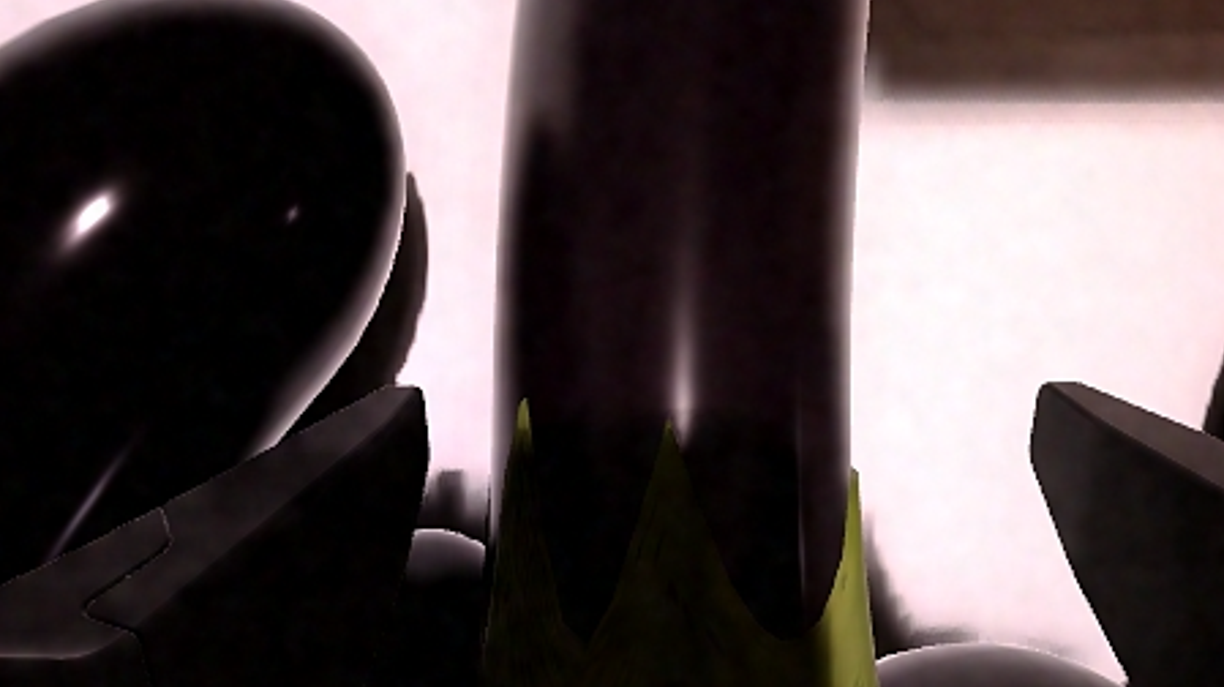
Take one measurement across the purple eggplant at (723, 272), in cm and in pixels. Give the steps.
Physical span ≈ 5.0 cm
Edges: (496, 272), (853, 272)
Span in pixels = 853 - 496 = 357 px
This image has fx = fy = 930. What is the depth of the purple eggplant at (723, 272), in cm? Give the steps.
Depth = focal length · physical span / span in pixels = 930 · 5.0 / 357 = 13.0 cm
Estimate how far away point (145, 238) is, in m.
0.10
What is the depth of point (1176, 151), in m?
0.23
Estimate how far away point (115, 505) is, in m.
0.11
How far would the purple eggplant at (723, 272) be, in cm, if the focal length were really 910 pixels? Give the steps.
Depth = focal length · physical span / span in pixels = 910 · 5.0 / 357 = 12.7 cm
